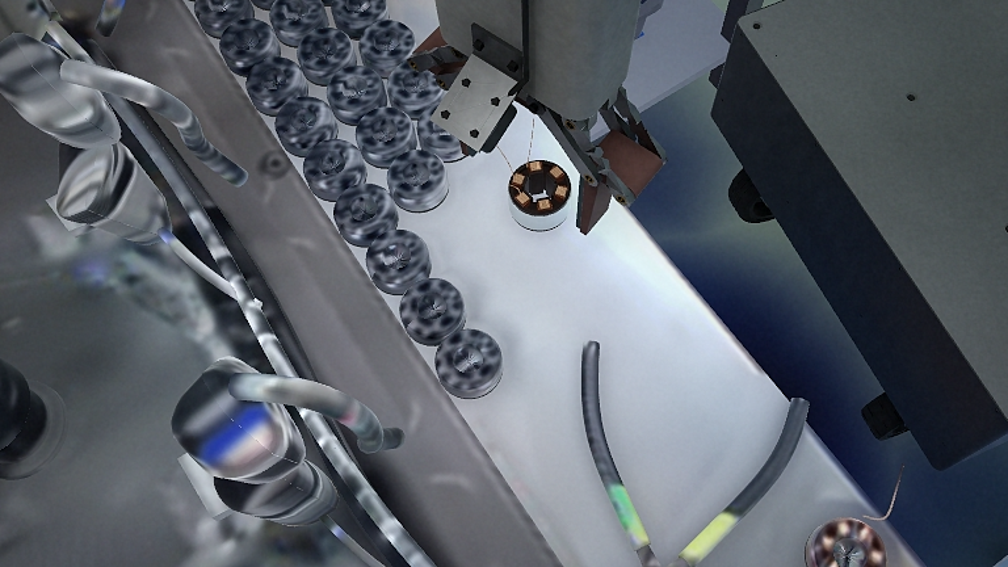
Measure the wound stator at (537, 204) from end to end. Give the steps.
Actual size ≈ 4.0 cm
Edge pixels: (534, 230), (544, 160)
Apparent size = √((544 - 534)² + (230 - 160)²) = 71 px
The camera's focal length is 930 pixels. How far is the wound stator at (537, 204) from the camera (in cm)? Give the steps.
Depth = focal length × actual size / apparent size = 930 × 4.0 / 71 = 52.4 cm
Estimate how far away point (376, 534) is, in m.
0.443
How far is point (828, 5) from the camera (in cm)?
113.1
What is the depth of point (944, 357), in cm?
97.6
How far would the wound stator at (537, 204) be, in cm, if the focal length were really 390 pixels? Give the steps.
Depth = focal length × actual size / apparent size = 390 × 4.0 / 71 = 22.0 cm
